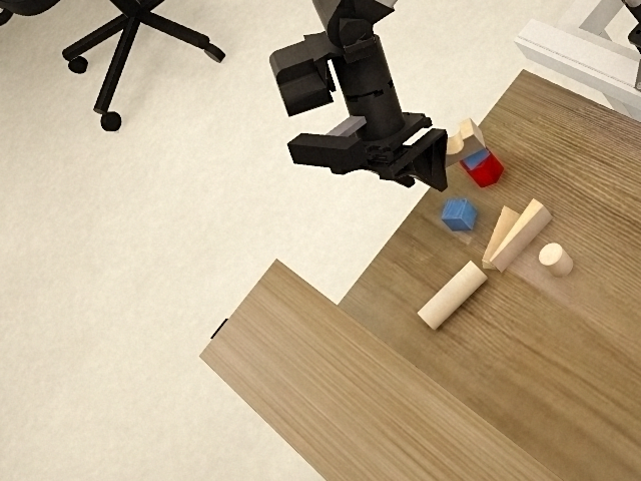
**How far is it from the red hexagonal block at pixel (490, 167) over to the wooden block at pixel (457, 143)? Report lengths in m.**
0.06 meters

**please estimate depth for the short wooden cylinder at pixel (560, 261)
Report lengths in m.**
1.40 meters

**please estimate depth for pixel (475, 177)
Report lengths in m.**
1.54 meters

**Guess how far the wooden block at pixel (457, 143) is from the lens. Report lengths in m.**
1.50 meters

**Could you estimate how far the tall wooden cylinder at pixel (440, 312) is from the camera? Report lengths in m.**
1.46 meters

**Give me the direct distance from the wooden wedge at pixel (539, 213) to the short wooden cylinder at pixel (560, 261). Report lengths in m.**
0.08 meters

